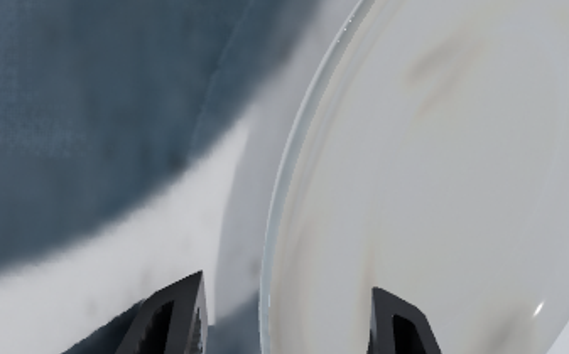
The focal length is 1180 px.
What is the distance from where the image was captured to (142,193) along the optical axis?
16.3cm

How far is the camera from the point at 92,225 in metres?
0.158

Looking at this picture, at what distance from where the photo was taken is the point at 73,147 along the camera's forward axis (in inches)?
5.95

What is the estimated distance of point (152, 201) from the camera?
16.5cm

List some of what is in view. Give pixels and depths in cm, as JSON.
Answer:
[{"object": "white saucer", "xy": [444, 176], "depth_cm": 20.8}]

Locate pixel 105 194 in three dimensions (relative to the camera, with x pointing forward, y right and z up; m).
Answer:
(0.158, -0.024, -0.002)

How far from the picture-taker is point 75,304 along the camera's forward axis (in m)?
0.161

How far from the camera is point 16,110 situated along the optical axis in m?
0.143

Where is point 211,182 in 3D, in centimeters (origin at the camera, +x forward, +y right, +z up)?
(17.2, -1.0, -0.1)

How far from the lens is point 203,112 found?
0.544 feet

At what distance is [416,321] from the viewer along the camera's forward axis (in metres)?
0.167
